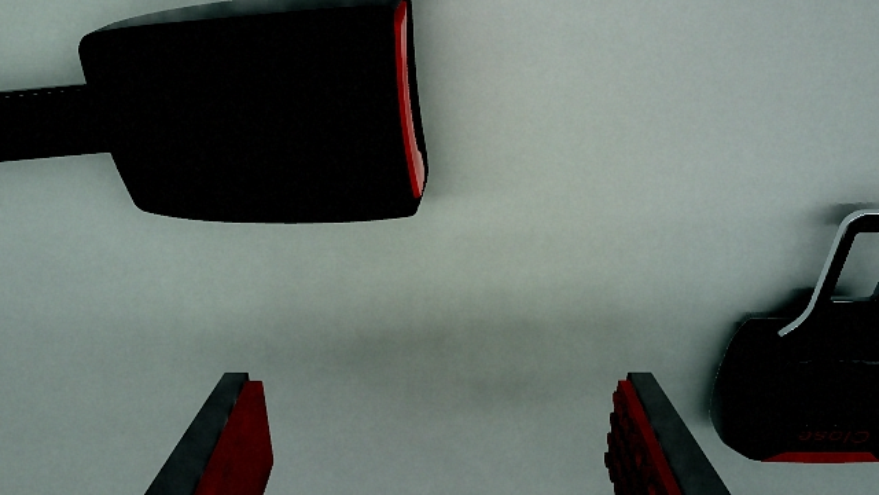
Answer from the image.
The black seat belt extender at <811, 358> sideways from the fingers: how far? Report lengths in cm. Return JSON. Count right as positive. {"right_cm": 10.8}
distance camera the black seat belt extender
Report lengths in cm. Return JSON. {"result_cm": 18.2}
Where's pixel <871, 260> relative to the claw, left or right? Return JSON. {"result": "right"}
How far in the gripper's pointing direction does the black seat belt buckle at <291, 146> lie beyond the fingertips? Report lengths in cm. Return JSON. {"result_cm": 2.8}
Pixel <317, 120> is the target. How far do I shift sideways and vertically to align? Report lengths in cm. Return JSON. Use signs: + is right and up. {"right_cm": -2.6, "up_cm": 5.4}
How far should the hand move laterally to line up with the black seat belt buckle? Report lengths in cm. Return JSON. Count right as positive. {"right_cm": -3.2}
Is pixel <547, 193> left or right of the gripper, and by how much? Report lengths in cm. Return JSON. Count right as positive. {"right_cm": 3.1}
